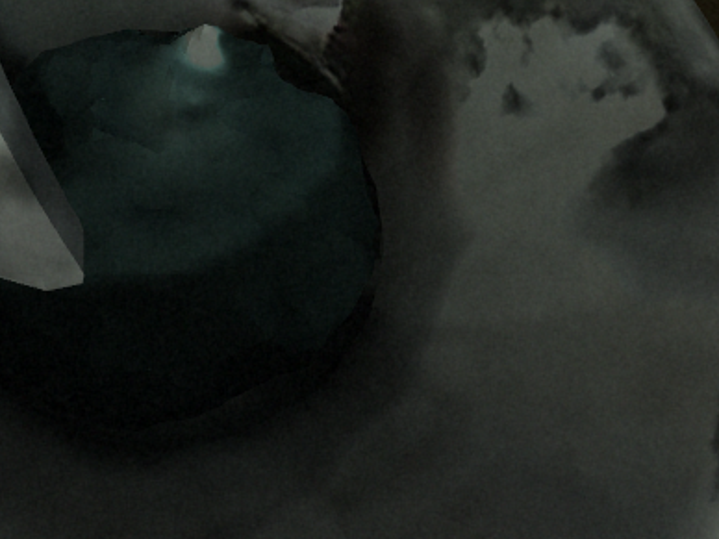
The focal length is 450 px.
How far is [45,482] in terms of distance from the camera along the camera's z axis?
0.082 meters

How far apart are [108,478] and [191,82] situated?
140 millimetres

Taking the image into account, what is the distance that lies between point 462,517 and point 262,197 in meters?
0.116

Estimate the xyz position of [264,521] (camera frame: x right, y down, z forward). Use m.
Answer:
(-0.018, 0.054, 0.083)

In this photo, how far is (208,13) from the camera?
180mm

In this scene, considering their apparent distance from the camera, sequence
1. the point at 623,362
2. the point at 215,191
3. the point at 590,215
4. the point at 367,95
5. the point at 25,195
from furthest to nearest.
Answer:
the point at 367,95, the point at 215,191, the point at 590,215, the point at 623,362, the point at 25,195

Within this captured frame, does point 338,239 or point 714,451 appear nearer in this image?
point 714,451

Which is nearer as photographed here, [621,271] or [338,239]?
[621,271]

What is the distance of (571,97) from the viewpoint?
0.114 meters

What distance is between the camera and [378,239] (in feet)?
0.705

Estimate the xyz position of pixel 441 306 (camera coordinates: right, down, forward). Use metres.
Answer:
(0.027, 0.012, 0.143)

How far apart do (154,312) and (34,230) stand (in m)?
0.088

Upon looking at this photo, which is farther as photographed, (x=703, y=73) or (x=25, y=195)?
(x=703, y=73)

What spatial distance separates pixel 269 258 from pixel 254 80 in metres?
0.073

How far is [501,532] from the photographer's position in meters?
0.061

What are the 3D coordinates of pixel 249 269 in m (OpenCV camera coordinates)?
(-0.035, 0.000, 0.138)

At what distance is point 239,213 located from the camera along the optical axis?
141 millimetres

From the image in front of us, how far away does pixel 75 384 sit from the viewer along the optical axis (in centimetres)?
11.7

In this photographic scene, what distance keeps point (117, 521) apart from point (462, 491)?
0.244ft

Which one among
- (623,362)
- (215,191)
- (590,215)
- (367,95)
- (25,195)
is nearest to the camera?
(25,195)

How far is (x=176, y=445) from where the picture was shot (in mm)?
174

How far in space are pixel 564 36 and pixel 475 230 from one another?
68 millimetres

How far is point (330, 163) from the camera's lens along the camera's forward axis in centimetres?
16.1
